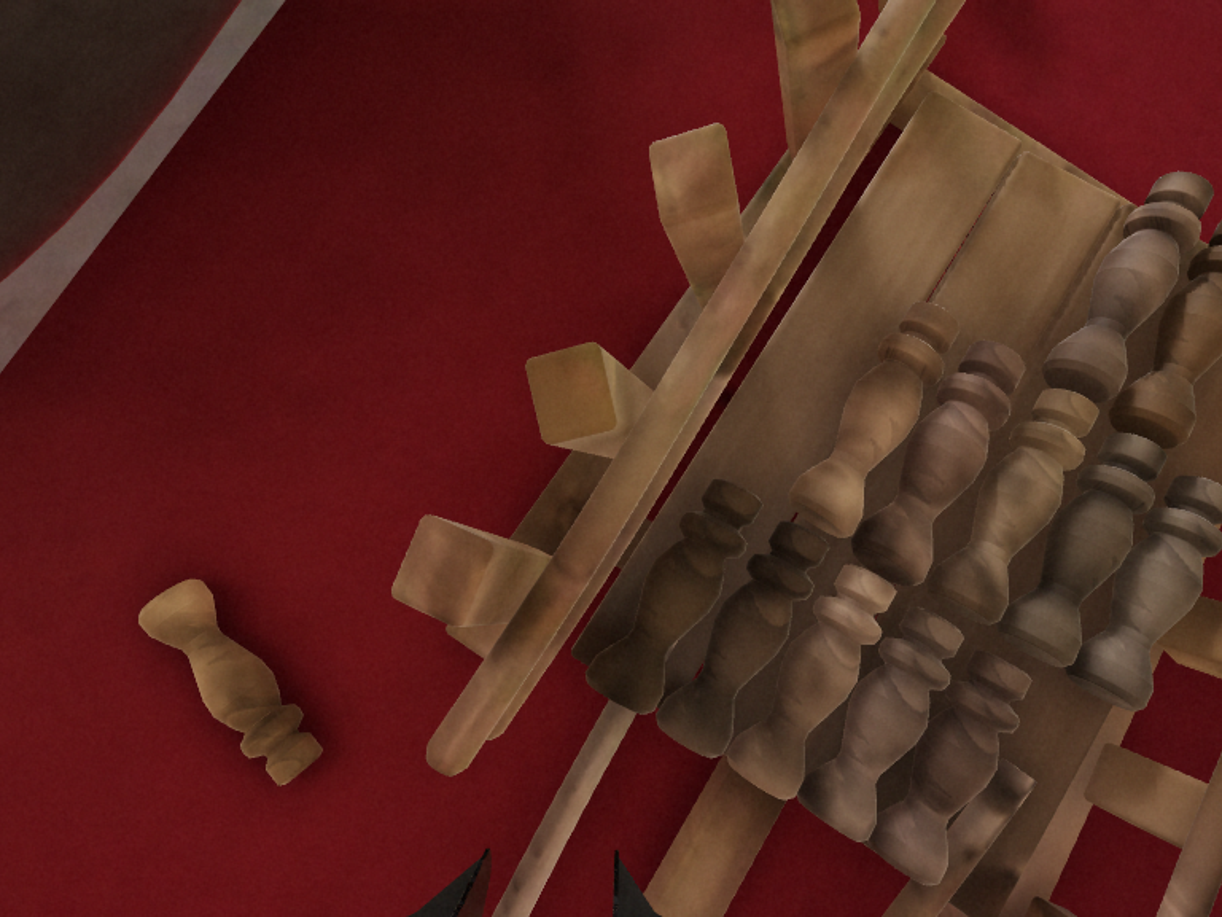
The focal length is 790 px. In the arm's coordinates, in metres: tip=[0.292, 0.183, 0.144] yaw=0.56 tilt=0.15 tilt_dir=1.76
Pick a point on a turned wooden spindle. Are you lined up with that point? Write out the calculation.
Turned wooden spindle: at (1173, 225)
Where the gripper would land: (565, 703)
Error right in the picture ~ 0.185 m
Error up in the picture ~ 0.154 m
Picture right, in the arm's axes = (cos(yaw), sin(yaw)) = (cos(0.56), sin(0.56)) = (0.847, 0.531)
Picture up, in the arm's axes = (-sin(yaw), cos(yaw)) = (-0.531, 0.847)
Move = error right * picture right + error up * picture up = 0.185 * (0.847, 0.531) + 0.154 * (-0.531, 0.847) = (0.075, 0.229) m
Target = tip + move = (0.292, 0.183) + (0.075, 0.229) = (0.367, 0.412) m
Distance to move = sqrt(0.075**2 + 0.229**2) = 0.241 m
Lined up (within 0.02 m)? 0.241 >= 0.02, so no
